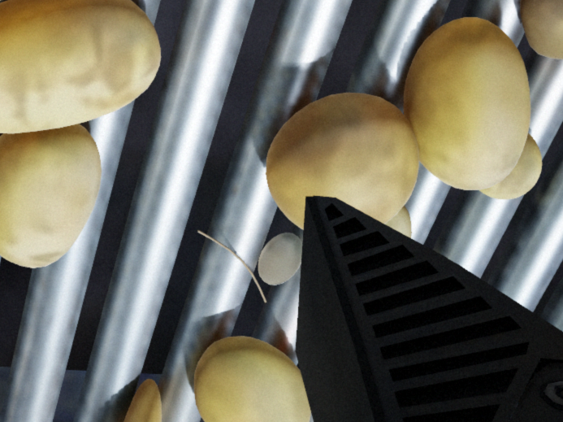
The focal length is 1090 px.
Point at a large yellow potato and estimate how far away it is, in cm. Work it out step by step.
Pixel: (456, 139)
Edges: (467, 17), (467, 190)
Size in the image = 190 - 17 = 173 px
Physical size ≈ 5.4 cm
Distance = focal length * physical size / size in the image = 1090 * 5.4 / 173 = 34.0 cm
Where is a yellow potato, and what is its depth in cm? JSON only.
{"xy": [84, 45], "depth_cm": 30.1}
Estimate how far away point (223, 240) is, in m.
0.39
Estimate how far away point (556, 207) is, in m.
0.41
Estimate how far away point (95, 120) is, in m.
0.35
